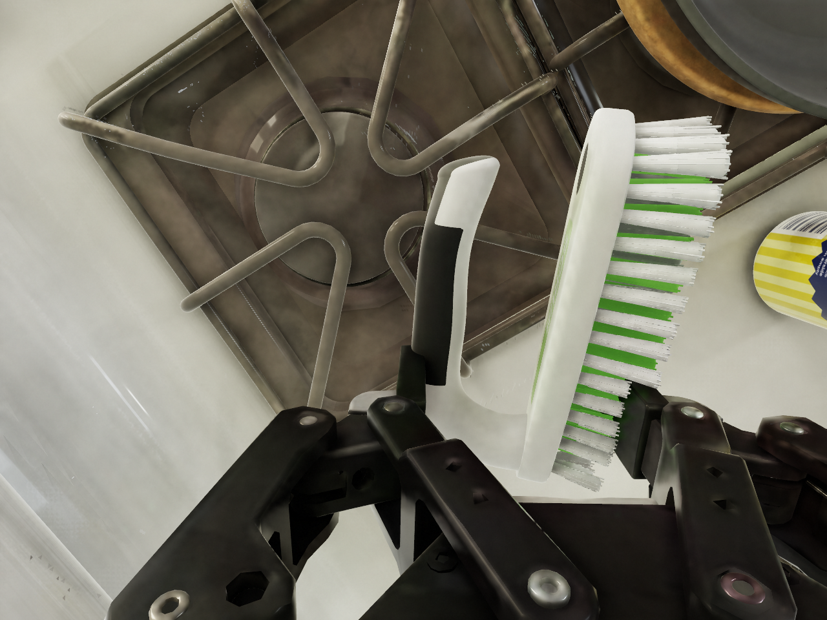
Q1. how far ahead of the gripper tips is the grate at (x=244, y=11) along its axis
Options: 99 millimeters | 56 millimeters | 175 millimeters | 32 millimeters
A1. 99 millimeters

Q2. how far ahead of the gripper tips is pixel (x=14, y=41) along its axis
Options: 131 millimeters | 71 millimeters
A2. 131 millimeters

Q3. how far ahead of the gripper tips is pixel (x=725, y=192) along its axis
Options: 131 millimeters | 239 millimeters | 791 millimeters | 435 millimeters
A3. 131 millimeters

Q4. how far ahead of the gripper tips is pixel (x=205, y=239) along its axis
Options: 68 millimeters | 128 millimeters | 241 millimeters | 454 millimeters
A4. 128 millimeters

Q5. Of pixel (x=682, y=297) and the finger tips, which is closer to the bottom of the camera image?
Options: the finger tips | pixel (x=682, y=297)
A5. the finger tips

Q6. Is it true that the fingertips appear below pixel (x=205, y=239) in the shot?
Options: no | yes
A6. yes

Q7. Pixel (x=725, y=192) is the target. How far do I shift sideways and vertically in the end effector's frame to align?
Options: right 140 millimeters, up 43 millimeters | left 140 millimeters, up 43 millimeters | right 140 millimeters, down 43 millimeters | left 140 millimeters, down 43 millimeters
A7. right 140 millimeters, up 43 millimeters

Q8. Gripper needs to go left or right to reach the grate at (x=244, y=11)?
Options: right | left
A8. left

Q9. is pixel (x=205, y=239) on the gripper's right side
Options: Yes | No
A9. No

